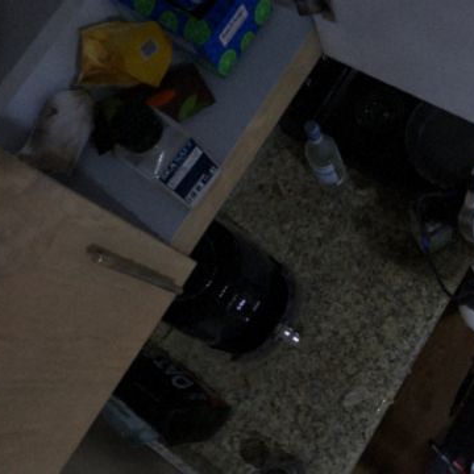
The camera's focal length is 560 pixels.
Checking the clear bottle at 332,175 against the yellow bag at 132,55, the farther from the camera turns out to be the clear bottle.
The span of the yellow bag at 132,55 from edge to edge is 12 centimeters.
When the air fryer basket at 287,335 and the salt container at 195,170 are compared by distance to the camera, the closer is the salt container.
